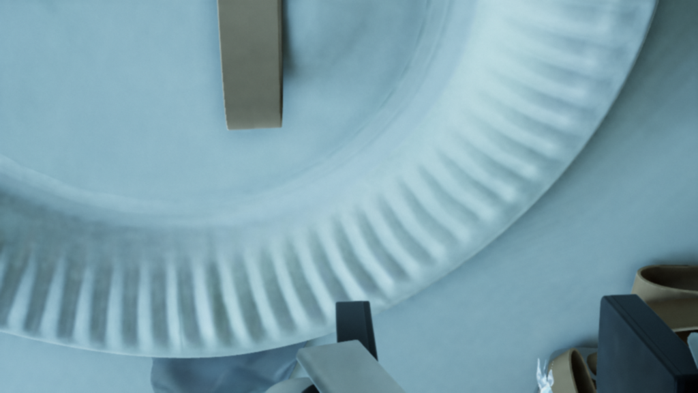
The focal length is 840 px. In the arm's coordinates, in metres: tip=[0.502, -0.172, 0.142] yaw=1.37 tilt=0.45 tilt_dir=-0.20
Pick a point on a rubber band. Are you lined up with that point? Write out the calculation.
Rubber band: pixel (261, 86)
Going straight down, the gripper lands at: (445, 157)
Error right in the image ≈ -0.044 m
Error up in the image ≈ 0.032 m
Image right, in the arm's axes = (cos(yaw), sin(yaw)) = (cos(1.37), sin(1.37)) = (0.199, 0.980)
Image up, in the arm's axes = (-sin(yaw), cos(yaw)) = (-0.980, 0.199)
Move = error right × image right + error up × image up = -0.044 × (0.199, 0.980) + 0.032 × (-0.980, 0.199) = (-0.040, -0.037) m
Goal = tip + move = (0.502, -0.172) + (-0.040, -0.037) = (0.462, -0.209) m
Distance to move = √((-0.040)² + (-0.037)²) = 0.054 m
Lined up (within 0.02 m)? 0.054 ≥ 0.02, so no
